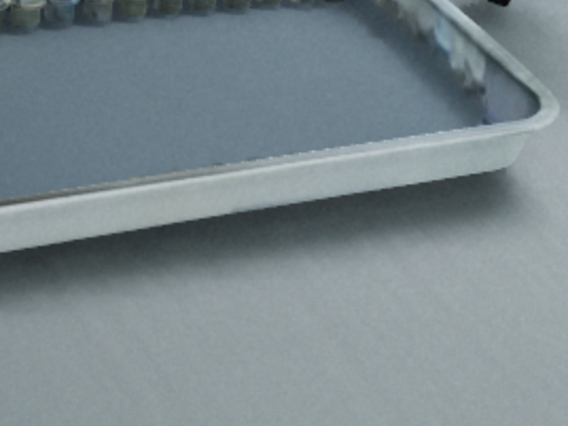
What distance is the rectangular tray at pixel (68, 98) from the camera at in metres? 1.143 m.
how far past the point at (73, 204) is the point at (107, 5), depth-wise
Report lengths in metres. 0.266 m.
Checking: how far is the point at (26, 51) from my camera right now in metres? 1.188 m.
How far does the camera sit from the point at (374, 45) in metres? 1.255 m.
How far is the point at (136, 174) from me, looking through this camera in metres? 1.076 m.
